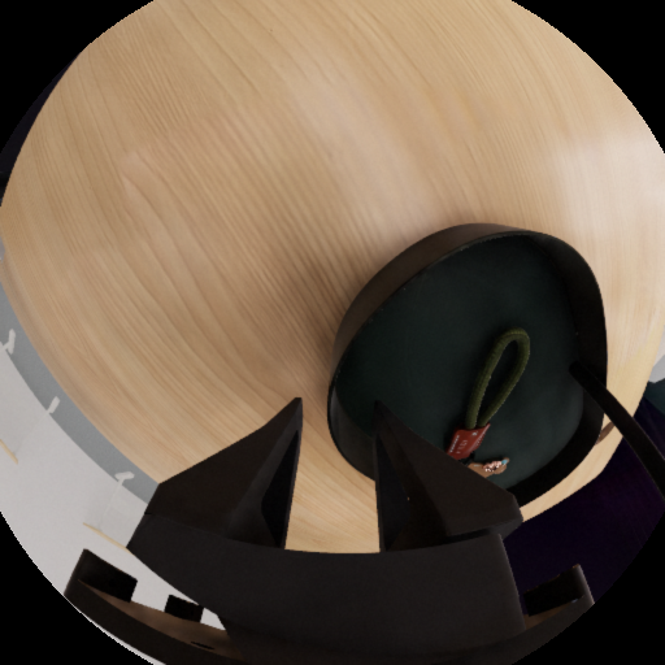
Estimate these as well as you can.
I'd like the distance from the camera to the surface at (96, 365). Estimated at 13.7 centimeters.
How far is the surface at (385, 492) from the keychain near (470, 440)? That's roughly 9.0 centimeters.
What distance separates the surface at (308, 183) from the camera? 9.0 centimeters or so.
What's the depth to the keychain near (470, 440)? 14.1 centimeters, roughly.
Let me know the depth of the surface at (385, 492). I'd say 8.4 centimeters.
